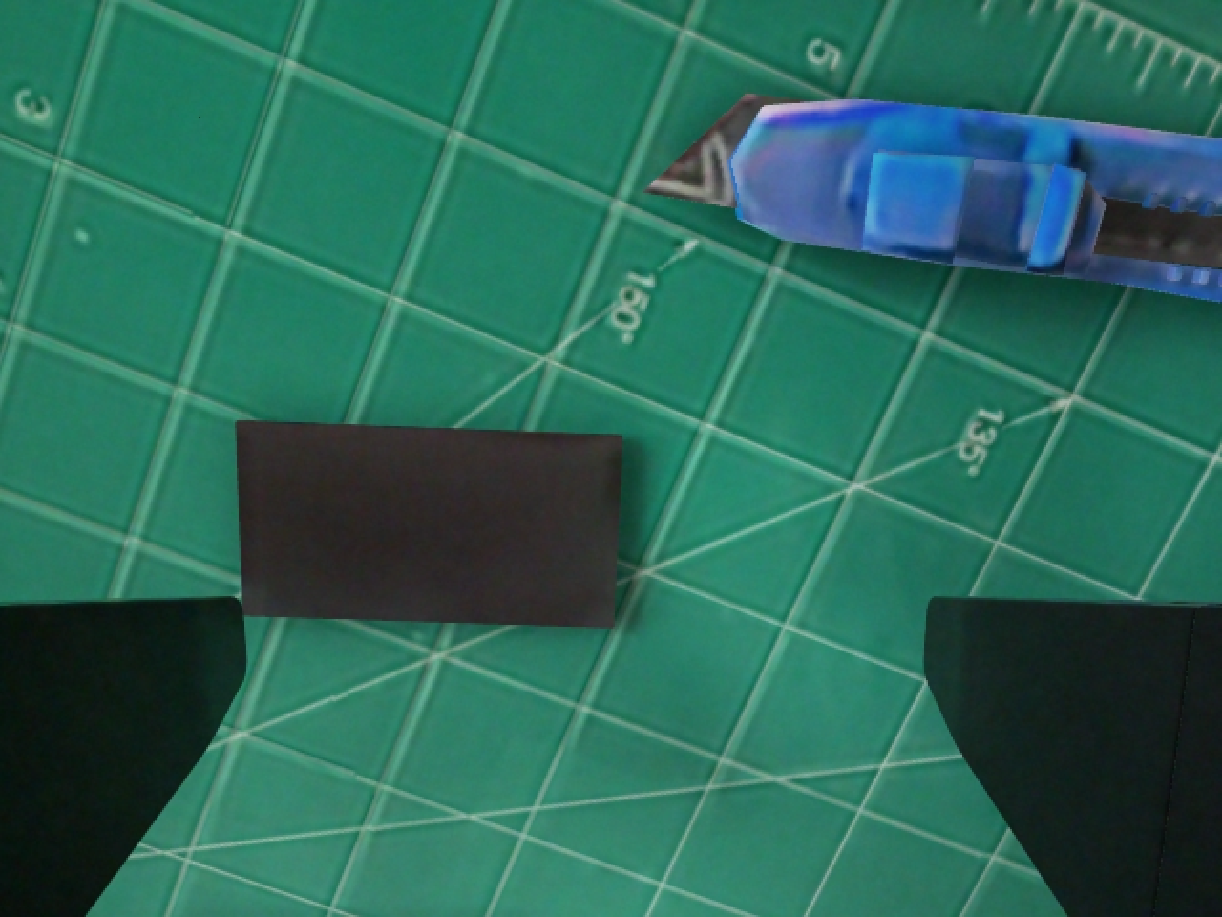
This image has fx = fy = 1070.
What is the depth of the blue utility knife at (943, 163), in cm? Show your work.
Actual span ≈ 2.1 cm
Edge pixels: (930, 261), (951, 106)
Span in the image = √((951 − 930)² + (261 − 106)²) = 156 px
Depth = focal length × actual span / span in the image = 1070 × 2.1 / 156 = 14.4 cm
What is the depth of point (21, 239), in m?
0.16
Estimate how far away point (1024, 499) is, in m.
0.17
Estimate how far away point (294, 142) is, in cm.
15.5
